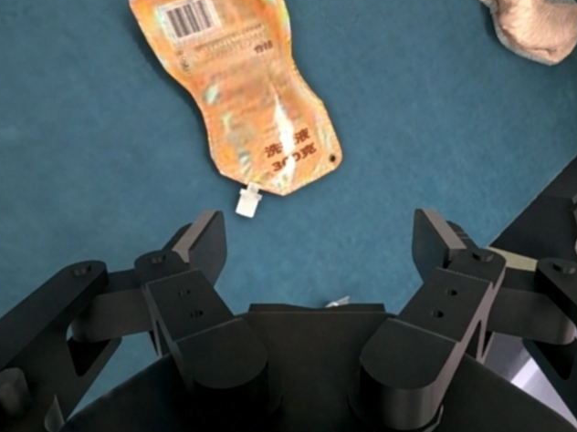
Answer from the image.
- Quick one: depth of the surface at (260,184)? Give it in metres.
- roughly 0.331 m
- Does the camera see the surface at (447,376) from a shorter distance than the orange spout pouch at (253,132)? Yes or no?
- yes
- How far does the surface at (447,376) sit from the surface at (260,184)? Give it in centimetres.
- roughly 27.8 cm
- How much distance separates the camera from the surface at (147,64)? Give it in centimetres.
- roughly 29.8 cm
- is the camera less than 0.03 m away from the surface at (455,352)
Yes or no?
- no
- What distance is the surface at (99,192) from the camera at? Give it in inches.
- roughly 11.9 in
